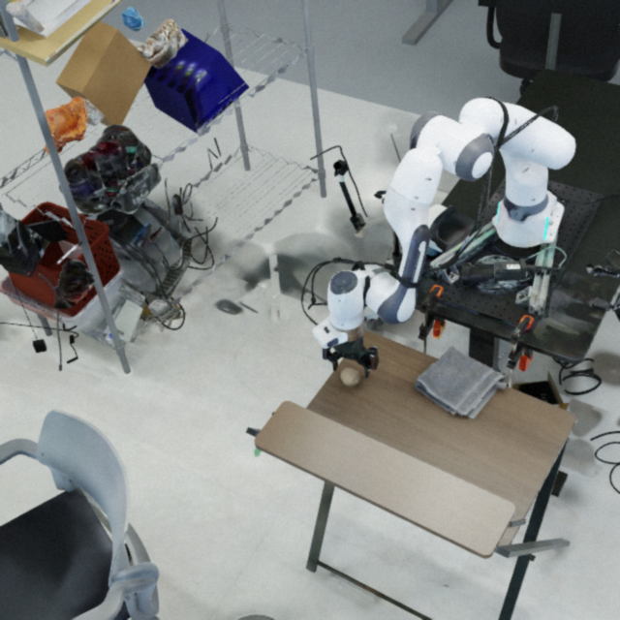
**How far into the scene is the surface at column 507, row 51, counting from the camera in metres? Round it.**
Roughly 4.1m.

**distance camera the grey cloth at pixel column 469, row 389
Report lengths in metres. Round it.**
About 2.7m from the camera.

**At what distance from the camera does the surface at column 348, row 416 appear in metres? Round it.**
That's 2.7m.

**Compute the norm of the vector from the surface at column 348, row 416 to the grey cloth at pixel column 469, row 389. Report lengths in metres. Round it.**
I get 0.3m.

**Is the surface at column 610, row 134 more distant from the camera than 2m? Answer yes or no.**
Yes

